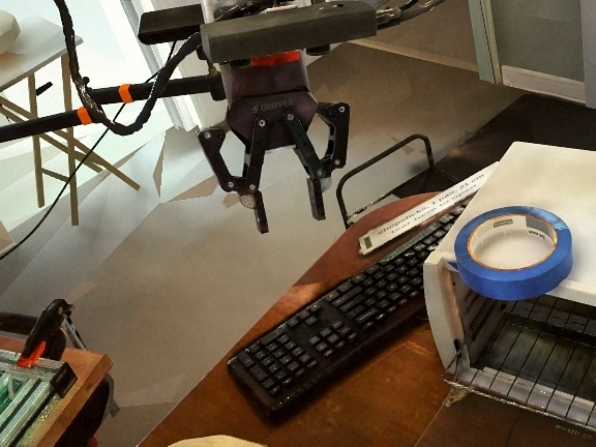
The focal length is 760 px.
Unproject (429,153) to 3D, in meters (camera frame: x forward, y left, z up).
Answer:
(2.069, -0.357, 0.189)

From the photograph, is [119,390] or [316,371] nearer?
[316,371]

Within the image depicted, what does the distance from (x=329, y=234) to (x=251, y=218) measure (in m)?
0.33

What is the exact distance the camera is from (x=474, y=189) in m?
1.18

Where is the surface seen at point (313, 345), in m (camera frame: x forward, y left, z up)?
(0.995, -0.019, -0.158)

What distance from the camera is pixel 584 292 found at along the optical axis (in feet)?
2.29

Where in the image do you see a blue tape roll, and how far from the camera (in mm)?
(469, 235), 763 mm

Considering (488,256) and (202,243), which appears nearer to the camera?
(488,256)

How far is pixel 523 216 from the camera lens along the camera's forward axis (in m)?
0.76

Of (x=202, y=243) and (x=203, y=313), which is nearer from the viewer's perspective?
(x=203, y=313)

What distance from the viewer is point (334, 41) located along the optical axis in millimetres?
587

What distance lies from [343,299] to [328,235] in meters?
1.44

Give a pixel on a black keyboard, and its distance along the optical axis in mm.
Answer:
(382, 286), 1049 mm

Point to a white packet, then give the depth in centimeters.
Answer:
[442, 205], 117.3 centimeters

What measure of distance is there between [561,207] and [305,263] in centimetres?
164.3

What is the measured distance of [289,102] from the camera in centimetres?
67.1

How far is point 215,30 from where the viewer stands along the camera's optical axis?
1.874 feet

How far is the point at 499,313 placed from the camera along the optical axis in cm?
93.0

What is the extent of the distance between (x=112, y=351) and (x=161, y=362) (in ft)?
0.65

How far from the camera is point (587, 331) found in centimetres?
86.1
